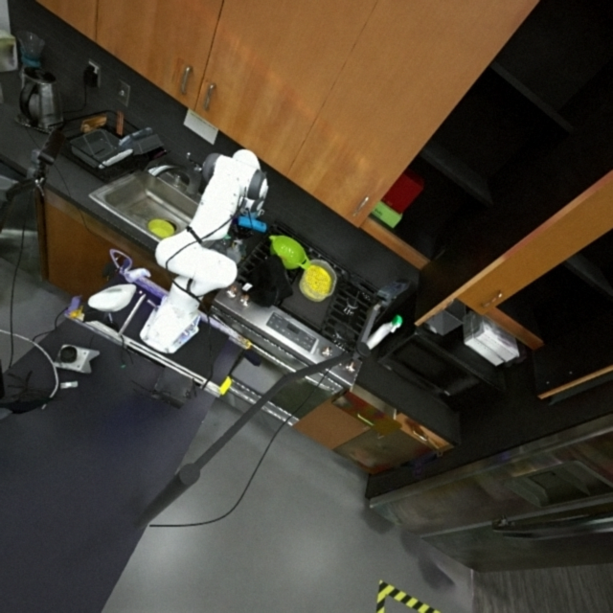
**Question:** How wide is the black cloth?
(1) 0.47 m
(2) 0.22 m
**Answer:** (2)

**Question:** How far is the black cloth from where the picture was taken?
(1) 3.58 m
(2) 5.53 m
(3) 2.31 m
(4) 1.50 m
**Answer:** (4)

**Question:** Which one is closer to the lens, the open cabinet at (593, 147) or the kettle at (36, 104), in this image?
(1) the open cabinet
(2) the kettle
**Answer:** (1)

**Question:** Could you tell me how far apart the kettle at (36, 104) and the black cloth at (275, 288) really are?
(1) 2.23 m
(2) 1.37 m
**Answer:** (2)

